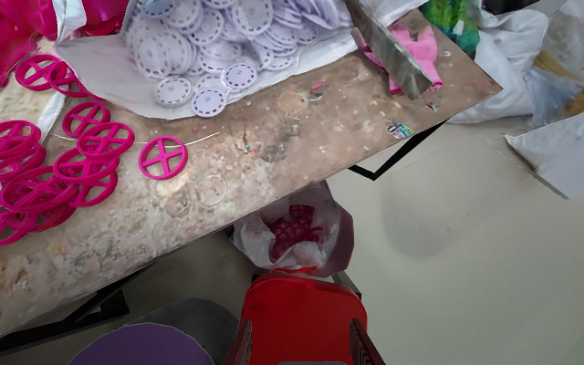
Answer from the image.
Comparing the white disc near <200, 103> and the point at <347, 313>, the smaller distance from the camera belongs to the white disc near <200, 103>.
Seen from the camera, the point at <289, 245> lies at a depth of 0.551 m.
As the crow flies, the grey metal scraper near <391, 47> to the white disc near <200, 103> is 0.285 m.
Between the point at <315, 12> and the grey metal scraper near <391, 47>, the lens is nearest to the grey metal scraper near <391, 47>.
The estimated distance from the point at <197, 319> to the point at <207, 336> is 0.074 m.
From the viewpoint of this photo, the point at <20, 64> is 0.281 m away.
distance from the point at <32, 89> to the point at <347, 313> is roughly 0.690 m
